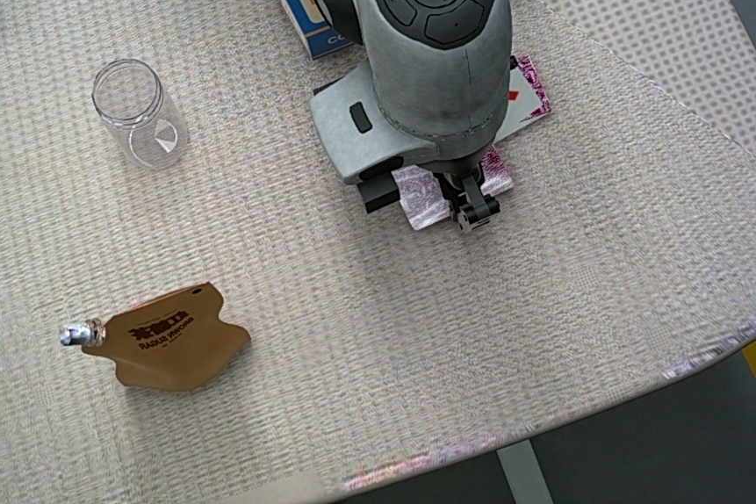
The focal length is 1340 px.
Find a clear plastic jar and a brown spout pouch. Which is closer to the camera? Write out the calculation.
Clear plastic jar: pixel (154, 120), depth ≈ 103.0 cm
Brown spout pouch: pixel (147, 350), depth ≈ 93.6 cm
Compare the depths: 93.6 < 103.0
Closer to the camera: brown spout pouch
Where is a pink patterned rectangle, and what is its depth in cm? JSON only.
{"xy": [529, 74], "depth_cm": 109.7}
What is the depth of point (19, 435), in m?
1.058
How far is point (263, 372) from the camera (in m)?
1.051
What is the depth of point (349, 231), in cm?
107.8
